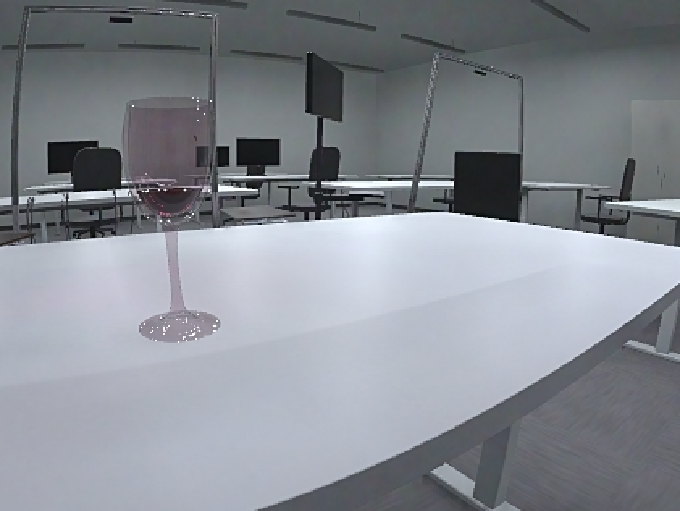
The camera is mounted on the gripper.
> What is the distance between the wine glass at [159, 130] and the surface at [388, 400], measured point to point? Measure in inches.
Close to 9.7 inches.
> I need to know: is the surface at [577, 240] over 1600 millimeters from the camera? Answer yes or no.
No.
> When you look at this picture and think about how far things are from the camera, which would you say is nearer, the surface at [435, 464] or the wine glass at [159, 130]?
The surface at [435, 464], it seems.
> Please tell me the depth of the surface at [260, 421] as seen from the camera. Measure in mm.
About 234 millimeters.
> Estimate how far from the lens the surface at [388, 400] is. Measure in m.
About 0.259 meters from the camera.
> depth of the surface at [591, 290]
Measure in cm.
Close to 47.6 centimeters.
